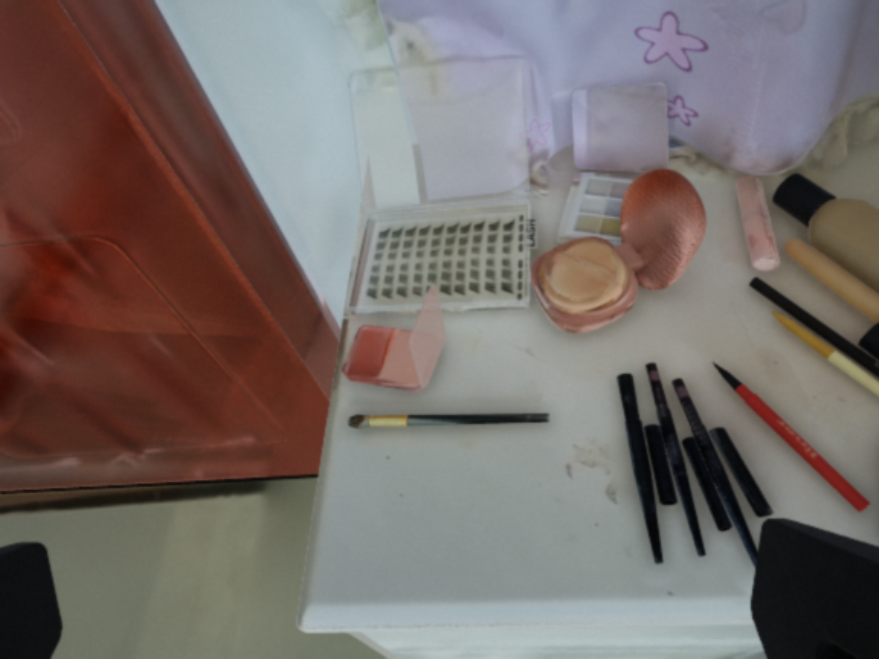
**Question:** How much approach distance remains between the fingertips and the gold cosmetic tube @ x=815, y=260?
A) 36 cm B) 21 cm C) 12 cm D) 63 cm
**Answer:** A

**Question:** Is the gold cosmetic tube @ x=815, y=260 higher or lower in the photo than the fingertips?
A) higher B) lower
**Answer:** A

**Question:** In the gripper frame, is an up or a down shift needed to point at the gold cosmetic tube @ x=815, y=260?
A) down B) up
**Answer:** A

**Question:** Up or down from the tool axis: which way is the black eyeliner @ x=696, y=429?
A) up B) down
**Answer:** B

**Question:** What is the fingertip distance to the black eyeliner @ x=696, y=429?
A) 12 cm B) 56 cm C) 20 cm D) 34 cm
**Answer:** D

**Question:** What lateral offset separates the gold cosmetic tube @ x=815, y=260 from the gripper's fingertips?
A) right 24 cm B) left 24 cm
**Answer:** A

